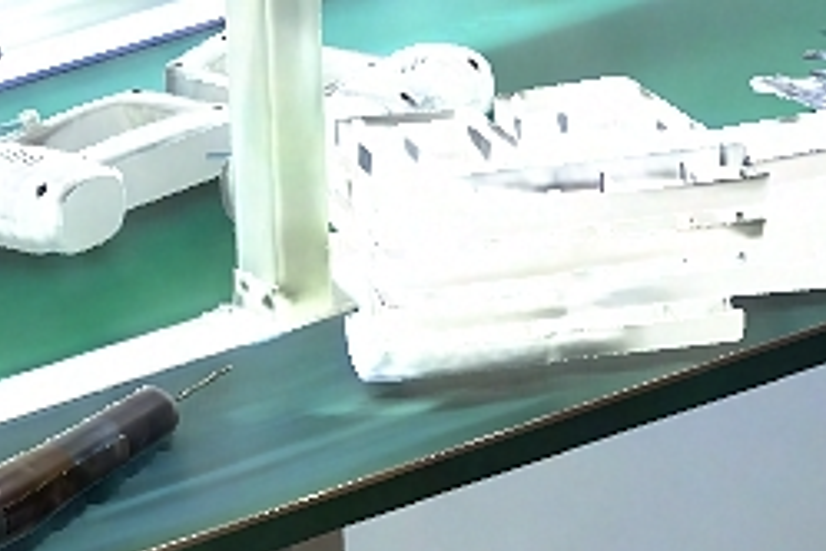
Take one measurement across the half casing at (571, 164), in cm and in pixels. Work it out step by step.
Real size ≈ 21.4 cm
Endpoints: (375, 182), (746, 149)
Size in the image = √((746 - 375)² + (182 - 149)²) = 372 px
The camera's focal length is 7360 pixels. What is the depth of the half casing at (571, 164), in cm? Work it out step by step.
Depth = focal length × real size / size in the image = 7360 × 21.4 / 372 = 423.4 cm
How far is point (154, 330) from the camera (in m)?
4.236
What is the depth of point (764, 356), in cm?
416.3
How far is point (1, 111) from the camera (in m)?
4.588
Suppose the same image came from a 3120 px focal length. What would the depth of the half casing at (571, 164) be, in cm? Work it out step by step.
Depth = focal length × real size / size in the image = 3120 × 21.4 / 372 = 179.5 cm
